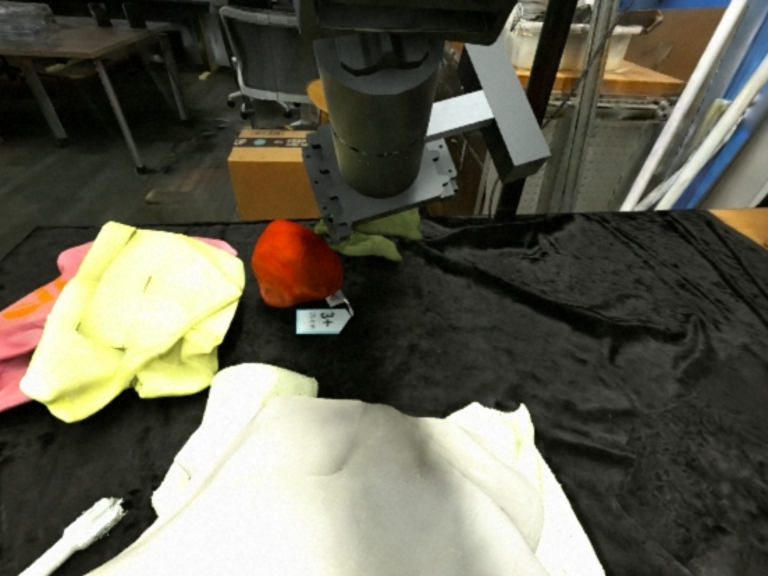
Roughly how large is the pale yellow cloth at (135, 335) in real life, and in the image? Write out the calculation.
Physical size: about 14.4 cm
Endpoints: (107, 403), (178, 233)
Apparent size = sqrt((178 - 107)^2 + (403 - 233)^2) = 184 px
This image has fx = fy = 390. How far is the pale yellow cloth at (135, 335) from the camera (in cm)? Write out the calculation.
Distance = focal length * physical size / apparent size = 390 * 14.4 / 184 = 30.5 cm
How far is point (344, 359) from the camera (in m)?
0.347
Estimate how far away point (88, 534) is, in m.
0.224
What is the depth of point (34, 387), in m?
0.231
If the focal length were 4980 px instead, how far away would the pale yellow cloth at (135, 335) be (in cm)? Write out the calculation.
Distance = focal length * physical size / apparent size = 4980 * 14.4 / 184 = 389.7 cm
